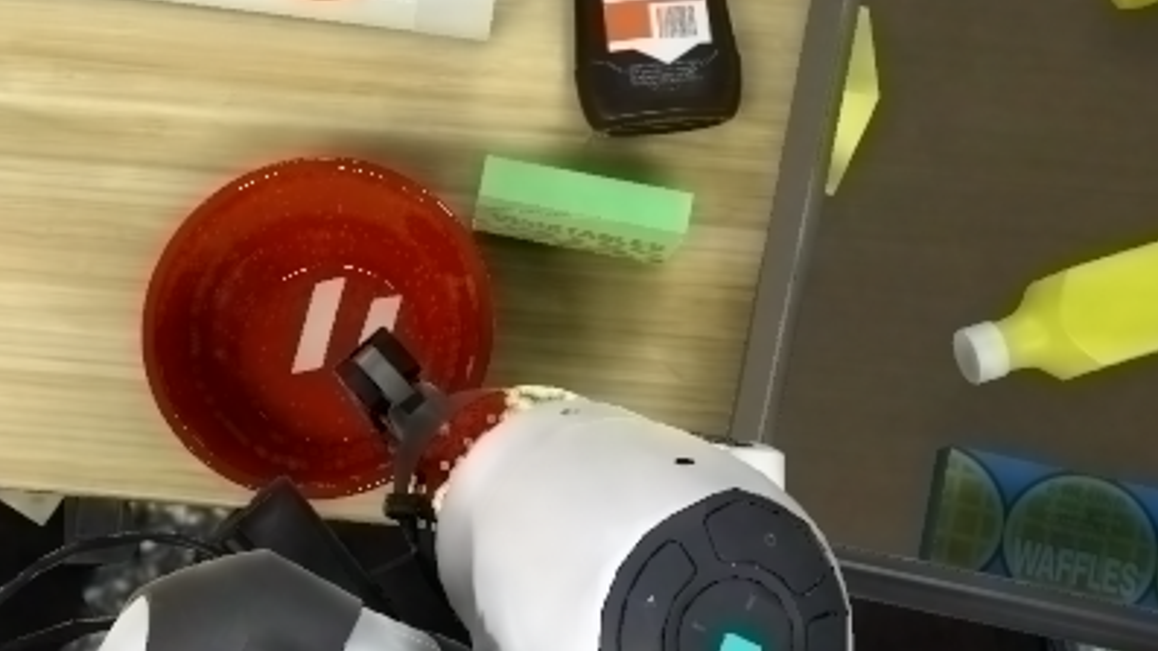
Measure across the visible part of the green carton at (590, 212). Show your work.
Physical size ≈ 9.5 cm
Edges: (478, 191), (685, 230)
Apparent size = √((685 − 478)² + (230 − 191)²) = 211 px
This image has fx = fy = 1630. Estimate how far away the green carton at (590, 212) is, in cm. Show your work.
Depth = focal length × physical size / apparent size = 1630 × 9.5 / 211 = 73.4 cm
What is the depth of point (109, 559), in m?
1.81
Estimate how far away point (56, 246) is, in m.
0.81
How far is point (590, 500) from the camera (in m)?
0.42
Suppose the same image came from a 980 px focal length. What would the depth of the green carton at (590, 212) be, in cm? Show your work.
Depth = focal length × physical size / apparent size = 980 × 9.5 / 211 = 44.1 cm
